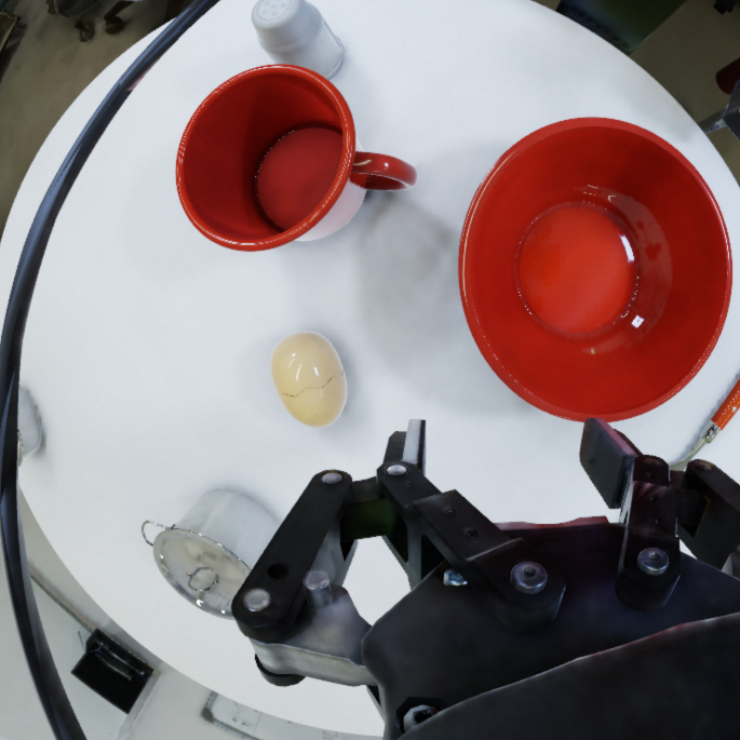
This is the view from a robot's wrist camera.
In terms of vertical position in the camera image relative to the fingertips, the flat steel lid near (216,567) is further down.
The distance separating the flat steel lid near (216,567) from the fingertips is 9.0 inches.
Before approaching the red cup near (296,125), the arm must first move 4.6 inches left and 6.3 inches up.
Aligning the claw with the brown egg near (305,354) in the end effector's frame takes 4.0 inches left and 0.7 inches up.
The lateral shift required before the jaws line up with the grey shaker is 3.8 inches left.
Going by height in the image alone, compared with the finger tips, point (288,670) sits lower.
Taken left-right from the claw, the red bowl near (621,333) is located 3.7 inches right.
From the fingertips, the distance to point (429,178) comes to 6.3 inches.
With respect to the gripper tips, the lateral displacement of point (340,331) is 3.5 inches left.
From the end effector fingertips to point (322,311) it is 5.8 inches.
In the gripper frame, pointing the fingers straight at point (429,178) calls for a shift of 1.3 inches left and 4.7 inches up.
